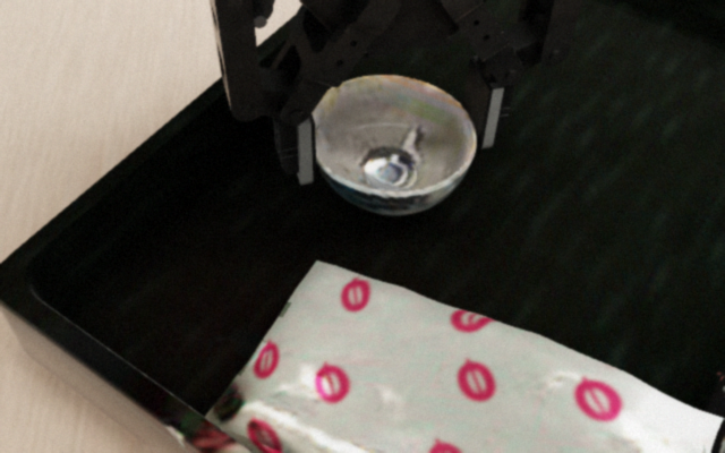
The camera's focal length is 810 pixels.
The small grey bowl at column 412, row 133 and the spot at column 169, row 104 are 137 millimetres apart.
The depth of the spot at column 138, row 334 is 333 millimetres.
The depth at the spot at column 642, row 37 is 457 millimetres.
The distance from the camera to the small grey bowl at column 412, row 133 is 379 millimetres.
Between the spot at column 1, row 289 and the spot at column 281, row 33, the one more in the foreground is the spot at column 1, row 289.
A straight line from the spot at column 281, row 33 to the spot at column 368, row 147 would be 72 millimetres long.
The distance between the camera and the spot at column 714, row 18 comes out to 447 millimetres.
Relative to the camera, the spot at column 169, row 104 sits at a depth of 429 millimetres.
